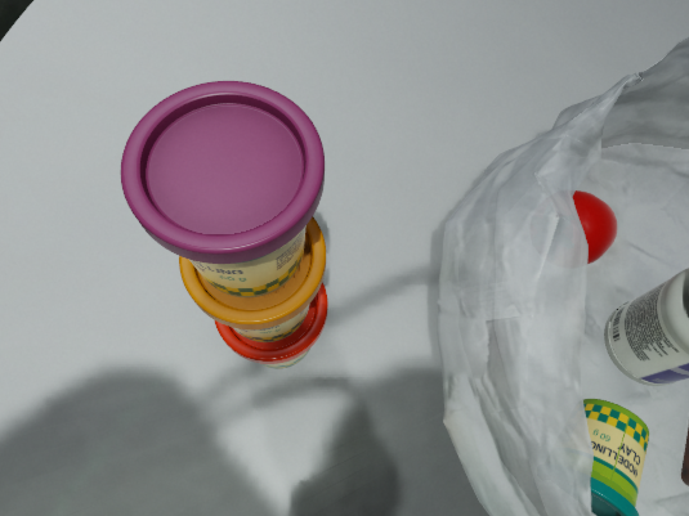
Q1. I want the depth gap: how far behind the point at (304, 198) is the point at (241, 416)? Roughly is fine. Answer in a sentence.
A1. With the point at (304, 198) set to zero depth, the point at (241, 416) sits at 14 cm.

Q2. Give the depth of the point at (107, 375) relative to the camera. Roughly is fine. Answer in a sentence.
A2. The camera sees the point at (107, 375) at a depth of 28 cm.

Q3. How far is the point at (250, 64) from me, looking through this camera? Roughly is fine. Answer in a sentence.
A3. The camera sees the point at (250, 64) at a depth of 36 cm.

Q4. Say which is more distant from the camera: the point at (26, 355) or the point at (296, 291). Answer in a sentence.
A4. Ranking the point at (26, 355) and the point at (296, 291) by depth, the farther comes out as the point at (26, 355).

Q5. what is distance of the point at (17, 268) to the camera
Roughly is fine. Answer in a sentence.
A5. From the viewpoint of this photo, the point at (17, 268) is 30 cm away.

